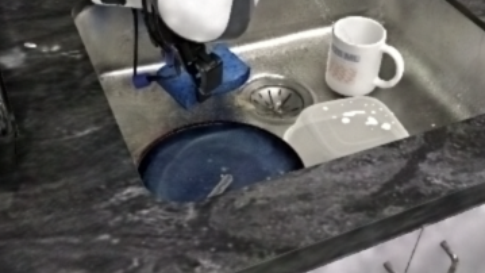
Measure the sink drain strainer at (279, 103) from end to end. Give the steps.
True size ~ 10.0 cm
Endpoints: (239, 103), (302, 103)
Size in pixels = 302 - 239 = 63 px
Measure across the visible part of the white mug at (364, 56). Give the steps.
True size ~ 10.9 cm
Endpoints: (328, 56), (400, 56)
Size in pixels = 400 - 328 = 72 px
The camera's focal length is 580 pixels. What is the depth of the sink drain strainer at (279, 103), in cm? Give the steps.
Depth = focal length * true size / size in pixels = 580 * 10.0 / 63 = 92.1 cm
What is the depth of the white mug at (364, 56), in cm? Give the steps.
Depth = focal length * true size / size in pixels = 580 * 10.9 / 72 = 87.8 cm
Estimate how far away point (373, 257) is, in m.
0.597
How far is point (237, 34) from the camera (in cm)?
53.1
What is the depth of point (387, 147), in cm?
61.2
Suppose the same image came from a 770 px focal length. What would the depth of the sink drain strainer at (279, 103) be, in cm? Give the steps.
Depth = focal length * true size / size in pixels = 770 * 10.0 / 63 = 122.2 cm
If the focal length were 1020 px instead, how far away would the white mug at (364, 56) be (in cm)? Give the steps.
Depth = focal length * true size / size in pixels = 1020 * 10.9 / 72 = 154.4 cm
